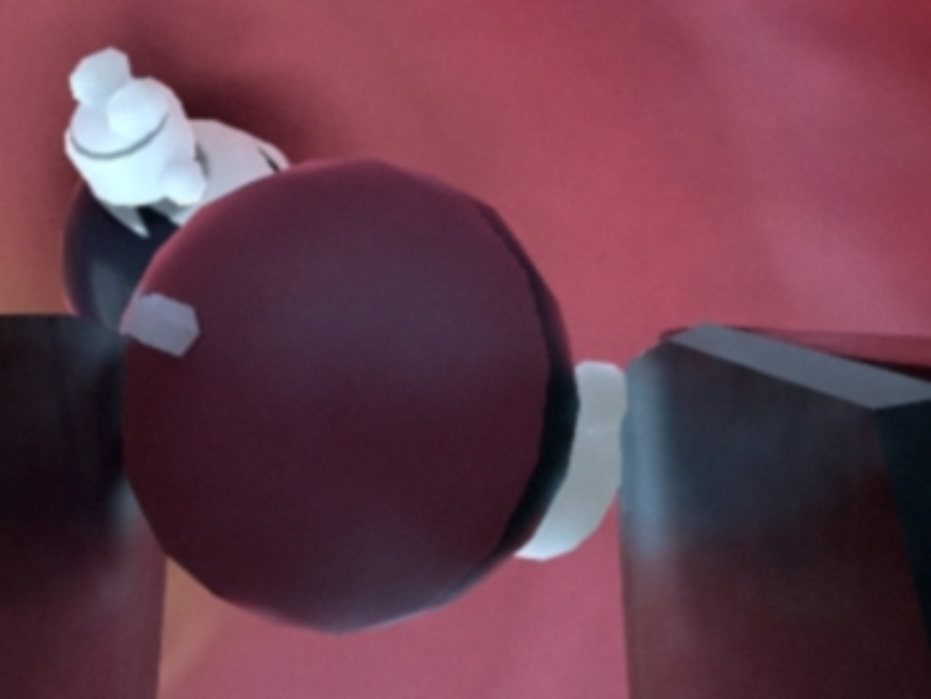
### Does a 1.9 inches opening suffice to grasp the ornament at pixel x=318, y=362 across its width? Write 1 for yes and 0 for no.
1

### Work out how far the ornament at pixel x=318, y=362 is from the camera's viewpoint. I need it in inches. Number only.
3.5

